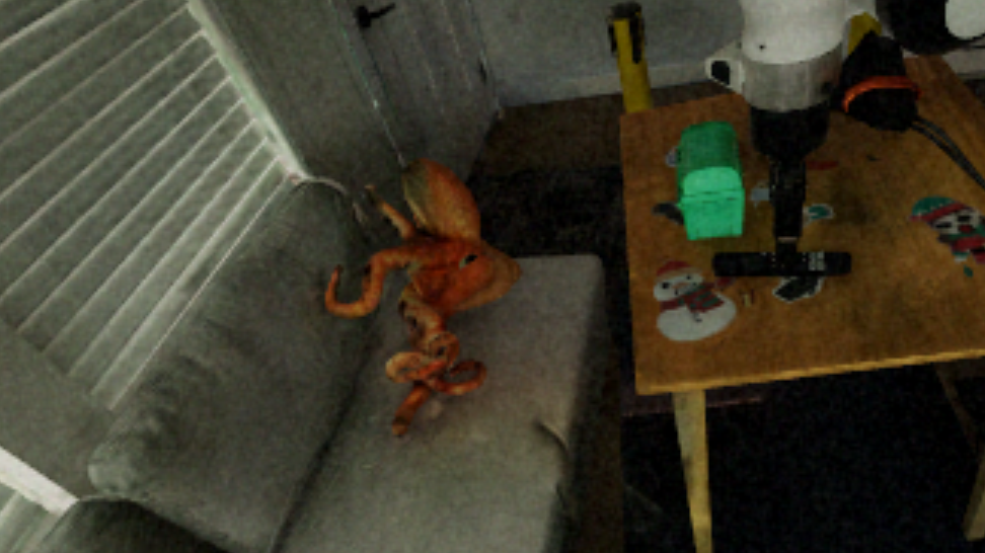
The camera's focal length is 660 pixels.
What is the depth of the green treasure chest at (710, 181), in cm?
86.7
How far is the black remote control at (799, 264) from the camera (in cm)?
73.6
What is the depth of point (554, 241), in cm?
243.5
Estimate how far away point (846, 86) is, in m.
0.60
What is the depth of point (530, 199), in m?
2.66
